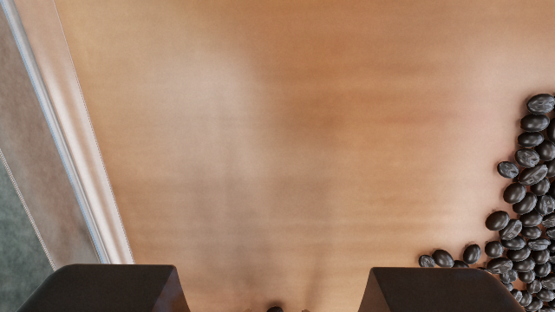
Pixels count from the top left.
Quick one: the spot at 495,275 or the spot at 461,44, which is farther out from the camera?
The spot at 495,275, it's more distant.

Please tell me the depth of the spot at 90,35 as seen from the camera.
Somewhere near 11 centimeters.

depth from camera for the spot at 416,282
5 centimeters.

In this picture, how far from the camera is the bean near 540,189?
It's roughly 12 centimeters from the lens.

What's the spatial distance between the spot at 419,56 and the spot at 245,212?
They're about 9 centimeters apart.

